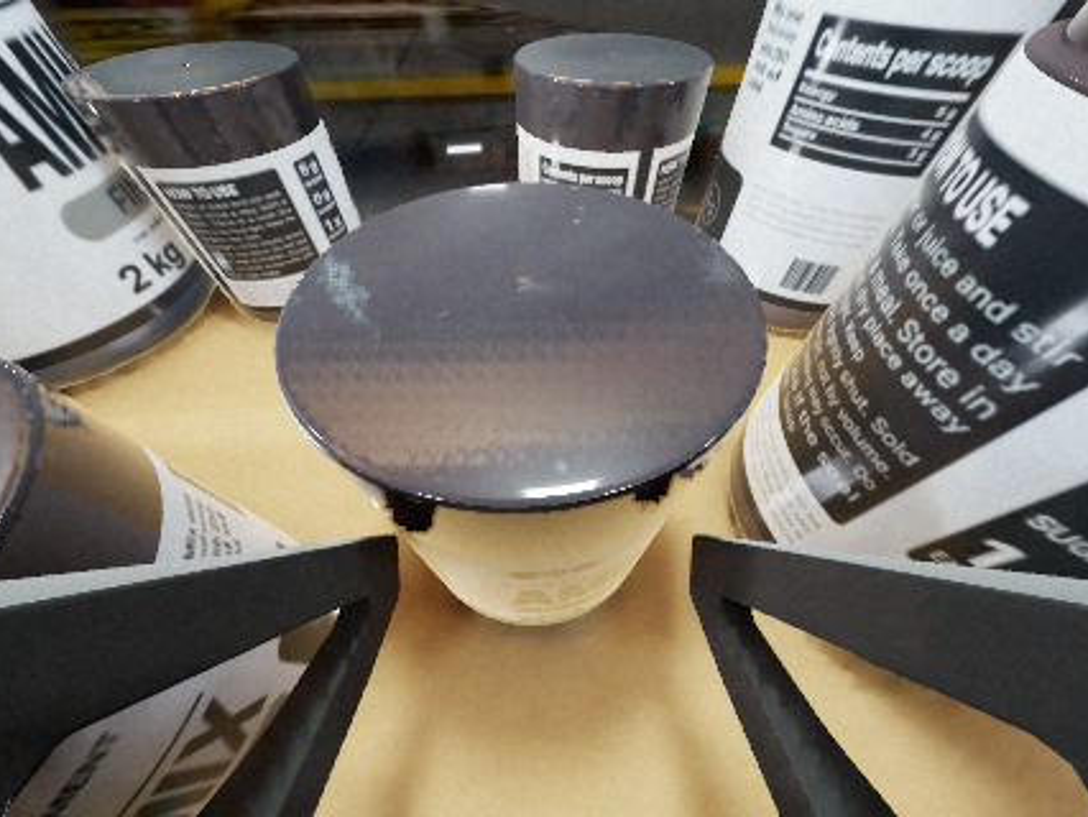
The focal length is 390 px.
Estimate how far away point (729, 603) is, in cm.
7.1
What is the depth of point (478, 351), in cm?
6.5
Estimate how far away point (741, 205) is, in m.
0.20
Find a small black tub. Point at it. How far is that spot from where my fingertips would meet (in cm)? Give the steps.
Where the fingertips would meet: at (544, 565), depth ≈ 8.5 cm
Small black tub: at (289, 223), depth ≈ 19.4 cm
Forward = object depth - fingertip depth = 19.4 - 8.5 = 10.9 cm
Right of the fingertips ≈ -12.8 cm
Down from the fingertips ≈ -12.8 cm
Total distance = √(forward² + right² + down²) = √(10.9² + (-12.8)² + (-12.8)²) = 21.1 cm
